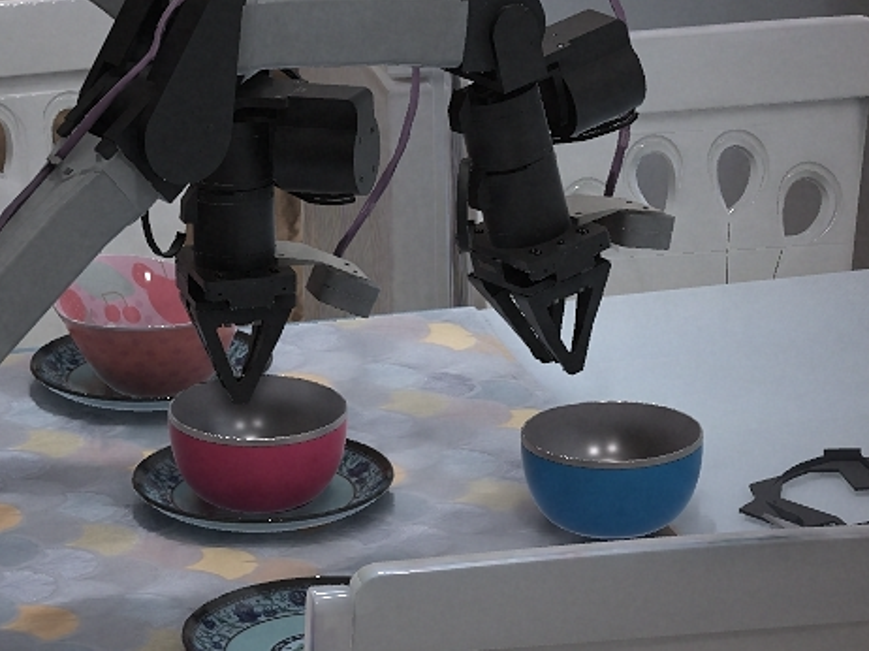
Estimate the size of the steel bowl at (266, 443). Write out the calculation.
Physical size ≈ 11.7 cm
Edge pixels: (171, 444), (343, 444)
Apparent size = 343 − 171 = 172 px
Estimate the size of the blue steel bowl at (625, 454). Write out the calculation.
Physical size ≈ 11.8 cm
Edge pixels: (523, 469), (701, 469)
Apparent size = 701 − 523 = 178 px
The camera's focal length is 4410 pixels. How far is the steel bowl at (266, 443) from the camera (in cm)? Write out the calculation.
Distance from the camera = focal length × physical size ÷ apparent size = 4410 × 11.7 ÷ 172 = 300.0 cm
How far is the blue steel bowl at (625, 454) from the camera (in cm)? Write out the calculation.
Distance from the camera = focal length × physical size ÷ apparent size = 4410 × 11.8 ÷ 178 = 292.3 cm
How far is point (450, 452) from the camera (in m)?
3.117
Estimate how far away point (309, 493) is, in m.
2.989
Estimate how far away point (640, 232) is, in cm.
297.5
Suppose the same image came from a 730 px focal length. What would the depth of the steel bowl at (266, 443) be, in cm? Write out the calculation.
Distance from the camera = focal length × physical size ÷ apparent size = 730 × 11.7 ÷ 172 = 49.7 cm
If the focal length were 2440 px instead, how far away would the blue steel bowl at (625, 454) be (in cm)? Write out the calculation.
Distance from the camera = focal length × physical size ÷ apparent size = 2440 × 11.8 ÷ 178 = 161.8 cm
